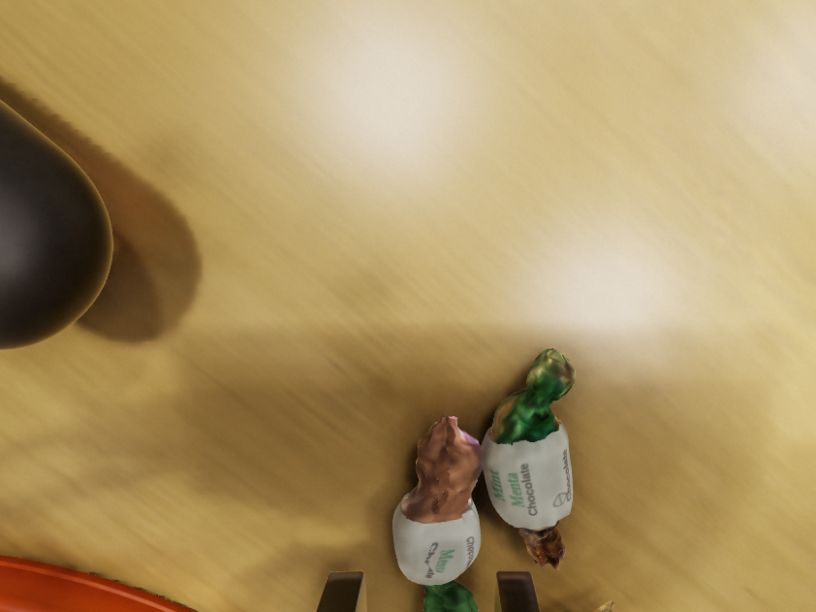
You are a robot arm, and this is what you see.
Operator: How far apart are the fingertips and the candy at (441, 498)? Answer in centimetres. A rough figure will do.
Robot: 2 cm.
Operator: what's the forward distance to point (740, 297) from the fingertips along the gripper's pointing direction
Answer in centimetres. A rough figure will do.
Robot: 3 cm.
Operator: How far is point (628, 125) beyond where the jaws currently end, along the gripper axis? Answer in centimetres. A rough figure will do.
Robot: 3 cm.
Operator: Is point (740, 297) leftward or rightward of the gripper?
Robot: Right.
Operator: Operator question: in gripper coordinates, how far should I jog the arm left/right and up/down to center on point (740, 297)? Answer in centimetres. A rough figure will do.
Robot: Right 7 cm, up 6 cm.
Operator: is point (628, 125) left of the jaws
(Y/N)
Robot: N.
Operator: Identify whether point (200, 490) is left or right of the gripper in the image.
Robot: Left.
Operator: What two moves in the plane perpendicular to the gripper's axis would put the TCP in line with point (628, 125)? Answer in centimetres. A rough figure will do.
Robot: Right 4 cm, up 10 cm.
